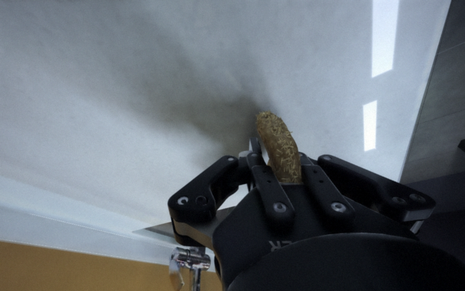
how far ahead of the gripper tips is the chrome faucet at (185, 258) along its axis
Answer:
0.12 meters
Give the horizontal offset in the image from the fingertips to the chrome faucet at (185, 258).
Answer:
left by 0.16 meters
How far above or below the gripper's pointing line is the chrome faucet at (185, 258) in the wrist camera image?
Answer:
down by 0.39 meters
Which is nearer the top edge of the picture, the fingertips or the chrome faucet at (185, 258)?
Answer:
the fingertips
